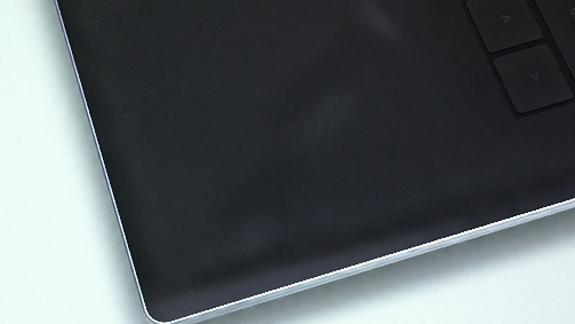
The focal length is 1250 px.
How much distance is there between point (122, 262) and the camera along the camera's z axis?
0.339 meters

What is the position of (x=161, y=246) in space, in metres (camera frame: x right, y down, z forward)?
(-0.033, 0.022, 0.326)

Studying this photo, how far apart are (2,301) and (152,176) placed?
5.3 cm

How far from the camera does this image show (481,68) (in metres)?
0.349

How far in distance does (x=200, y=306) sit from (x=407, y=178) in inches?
2.54

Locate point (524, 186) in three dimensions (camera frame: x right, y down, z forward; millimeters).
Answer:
(61, 6, 332)

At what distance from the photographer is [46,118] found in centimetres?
36.0

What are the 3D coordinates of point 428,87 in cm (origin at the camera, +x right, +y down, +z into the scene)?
(3.8, -2.0, 34.6)

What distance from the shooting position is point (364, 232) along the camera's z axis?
0.327 metres

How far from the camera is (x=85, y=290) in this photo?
335 millimetres

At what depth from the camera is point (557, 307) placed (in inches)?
13.02

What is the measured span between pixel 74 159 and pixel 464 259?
4.41 inches

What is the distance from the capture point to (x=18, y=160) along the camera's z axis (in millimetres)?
354

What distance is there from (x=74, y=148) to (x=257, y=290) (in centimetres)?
7.4

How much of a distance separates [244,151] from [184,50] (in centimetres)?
3.7

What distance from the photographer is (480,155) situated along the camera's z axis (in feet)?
1.103

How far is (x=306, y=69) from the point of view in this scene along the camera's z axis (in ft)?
1.149
